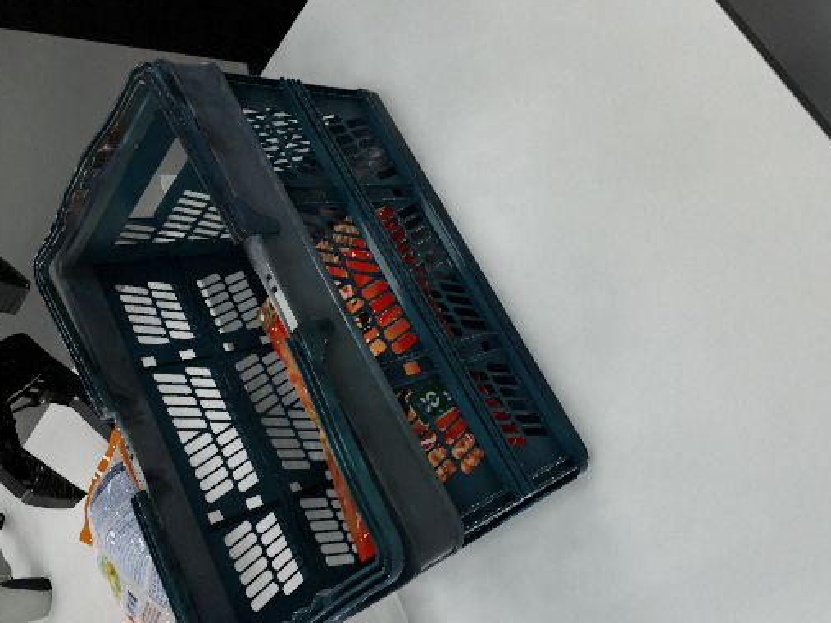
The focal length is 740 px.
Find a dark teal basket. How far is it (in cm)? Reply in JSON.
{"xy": [213, 143], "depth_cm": 38.3}
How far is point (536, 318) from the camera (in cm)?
45.7
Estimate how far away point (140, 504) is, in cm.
44.1
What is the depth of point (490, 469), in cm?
38.5
